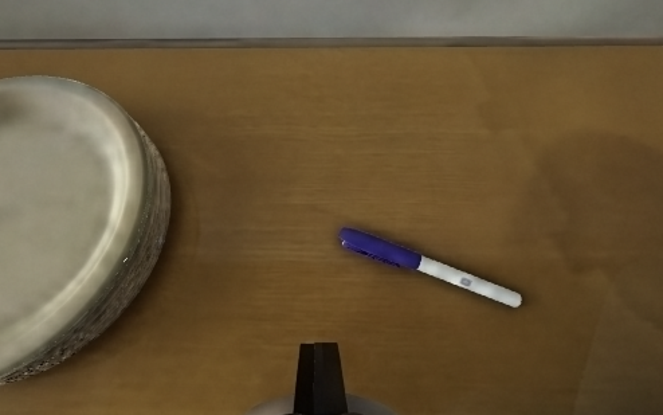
What is the Euclidean distance between the stacked plates located at <118, 304> and the spot at pixel <639, 318>? Roughly 369 mm.
Checking: how far is the marker located at <485, 285> from my camera right now? Roughly 249 mm.
Compared with the spot at pixel <57, 11>, is the stacked plates located at <118, 304> closer to the camera? Answer yes or no. Yes.
Depth-wise, which is further back, the spot at pixel <11, 30> or the spot at pixel <462, 394>? The spot at pixel <11, 30>.
what is distance of the spot at pixel <639, 318> to the camera Roughly 257 mm.
Estimate the distance from the camera to the spot at pixel <152, 218>. Roughly 227 mm.
Next, the distance between the marker located at <485, 285> and the spot at pixel <11, 30>. Roughly 556 mm.
